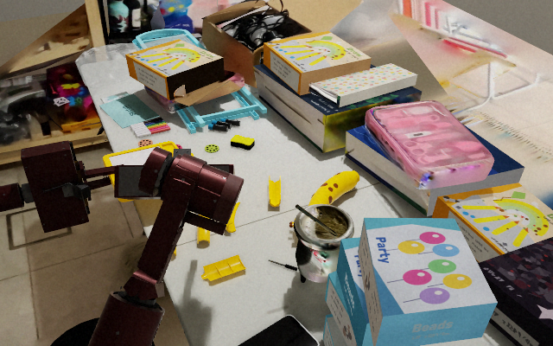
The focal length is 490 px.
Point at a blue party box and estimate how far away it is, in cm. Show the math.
Pixel: (416, 270)
Edges: (419, 217), (436, 343)
Apparent size = sqrt((436 - 419)**2 + (343 - 217)**2) = 127 px
Actual size ~ 15.0 cm
Distance = focal length * actual size / apparent size = 490 * 15.0 / 127 = 57.9 cm
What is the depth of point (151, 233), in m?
0.504
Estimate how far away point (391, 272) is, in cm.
53.8
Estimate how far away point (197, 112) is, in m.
1.238
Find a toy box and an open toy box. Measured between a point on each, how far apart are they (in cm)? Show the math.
Toy box: pixel (314, 52), depth ~ 123.1 cm
Open toy box: pixel (162, 68), depth ~ 121.3 cm
Offset in the image plane ~ 38.2 cm
Depth offset = 123.1 - 121.3 = 1.8 cm
Total distance = sqrt(offset in the image plane**2 + depth offset**2) = sqrt(38.2**2 + 1.8**2) = 38.2 cm
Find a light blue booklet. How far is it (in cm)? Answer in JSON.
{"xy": [133, 115], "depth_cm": 125.8}
